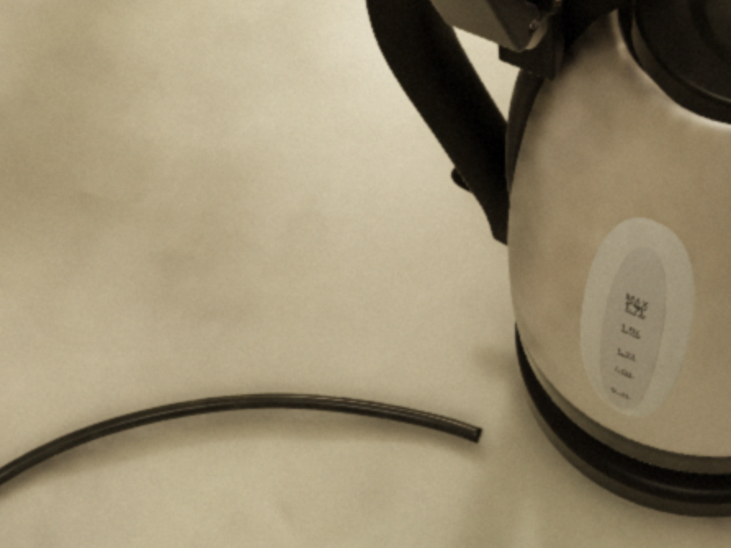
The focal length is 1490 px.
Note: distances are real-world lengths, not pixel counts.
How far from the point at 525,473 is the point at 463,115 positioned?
157 mm

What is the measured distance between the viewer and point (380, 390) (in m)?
0.66

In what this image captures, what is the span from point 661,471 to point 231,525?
0.601 feet

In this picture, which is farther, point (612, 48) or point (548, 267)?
point (548, 267)

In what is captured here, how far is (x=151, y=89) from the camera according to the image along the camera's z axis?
0.77m

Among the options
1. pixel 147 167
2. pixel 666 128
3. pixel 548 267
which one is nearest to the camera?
pixel 666 128

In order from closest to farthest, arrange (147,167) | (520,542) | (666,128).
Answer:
(666,128)
(520,542)
(147,167)

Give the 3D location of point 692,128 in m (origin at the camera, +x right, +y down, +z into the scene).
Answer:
(0.098, -0.044, 0.445)

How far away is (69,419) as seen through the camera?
0.68m

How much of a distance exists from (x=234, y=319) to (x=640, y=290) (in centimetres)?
25.1

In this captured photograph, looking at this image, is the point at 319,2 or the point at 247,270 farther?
the point at 319,2

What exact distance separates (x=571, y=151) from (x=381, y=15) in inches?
4.10

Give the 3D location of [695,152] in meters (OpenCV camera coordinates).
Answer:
(0.100, -0.037, 0.449)

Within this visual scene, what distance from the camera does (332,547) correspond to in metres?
0.63

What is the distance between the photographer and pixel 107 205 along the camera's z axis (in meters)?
0.73

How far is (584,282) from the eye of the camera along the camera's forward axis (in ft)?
1.67

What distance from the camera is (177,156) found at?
0.74 metres

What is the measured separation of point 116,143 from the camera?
750mm

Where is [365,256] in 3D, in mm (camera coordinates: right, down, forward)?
(0, -8, 699)

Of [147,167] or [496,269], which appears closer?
[496,269]

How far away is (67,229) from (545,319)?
0.28 meters

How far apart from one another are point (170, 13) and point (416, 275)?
211mm

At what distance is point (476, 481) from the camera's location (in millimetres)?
635
